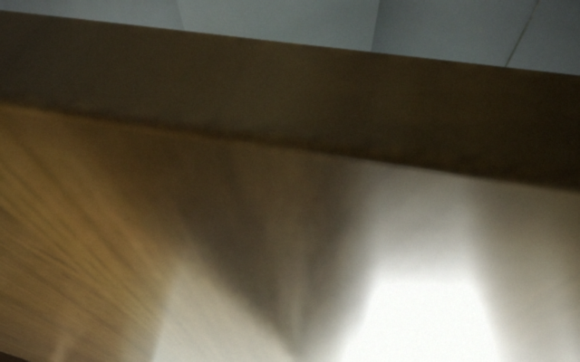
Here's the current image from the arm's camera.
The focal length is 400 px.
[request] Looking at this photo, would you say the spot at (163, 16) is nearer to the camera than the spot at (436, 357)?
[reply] no
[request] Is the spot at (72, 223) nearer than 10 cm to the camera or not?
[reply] yes
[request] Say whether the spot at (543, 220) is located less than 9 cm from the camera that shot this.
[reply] yes
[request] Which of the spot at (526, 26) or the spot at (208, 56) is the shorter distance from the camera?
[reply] spot at (208, 56)
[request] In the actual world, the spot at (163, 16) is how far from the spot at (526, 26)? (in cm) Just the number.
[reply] 138.9
